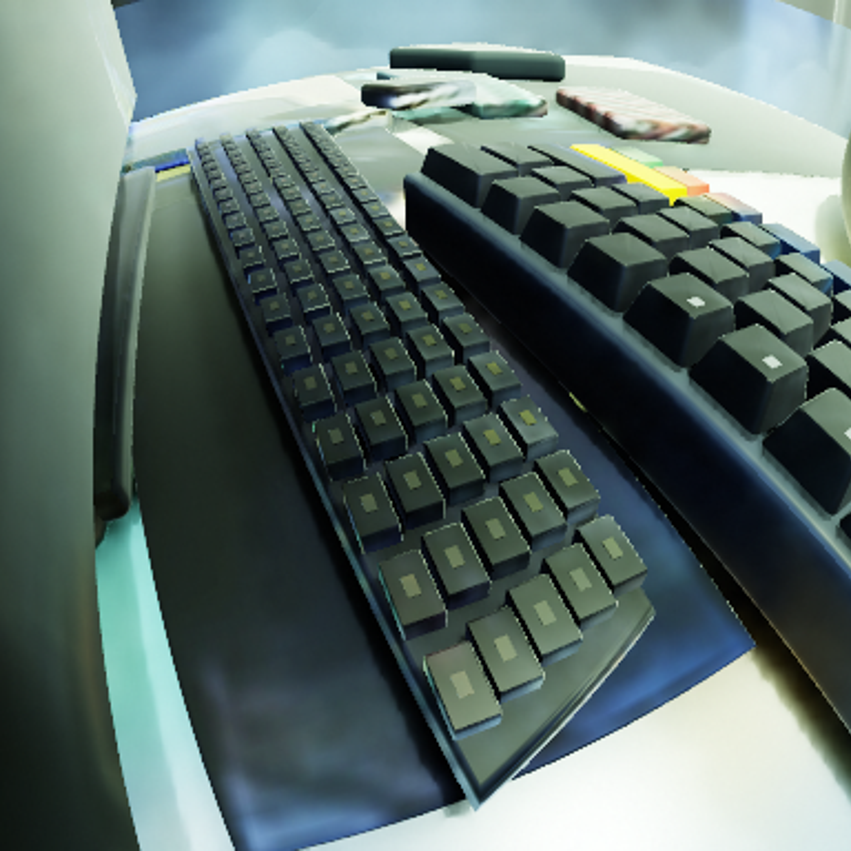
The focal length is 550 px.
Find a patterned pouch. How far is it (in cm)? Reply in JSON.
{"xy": [626, 122], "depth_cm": 26.8}
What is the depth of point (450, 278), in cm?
16.5
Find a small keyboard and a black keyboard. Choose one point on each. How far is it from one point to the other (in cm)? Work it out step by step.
Small keyboard: at (798, 468), depth: about 7.0 cm
Black keyboard: at (561, 586), depth: about 6.9 cm
Gap across the image: about 4.4 cm
Depth gap = 7.0 - 6.9 = 0.1 cm
Total distance = sqrt(gap across the image^2 + depth gap^2) = sqrt(4.4^2 + 0.1^2) = 4.4 cm
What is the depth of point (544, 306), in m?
0.12
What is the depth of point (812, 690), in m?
0.07
